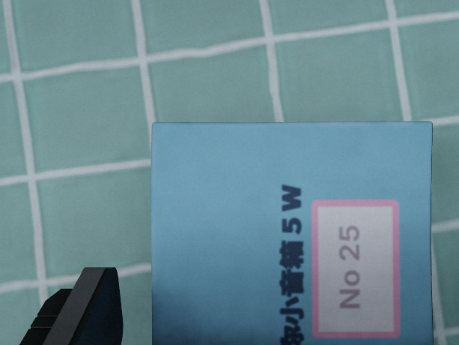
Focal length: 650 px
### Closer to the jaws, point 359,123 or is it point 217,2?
Point 359,123.

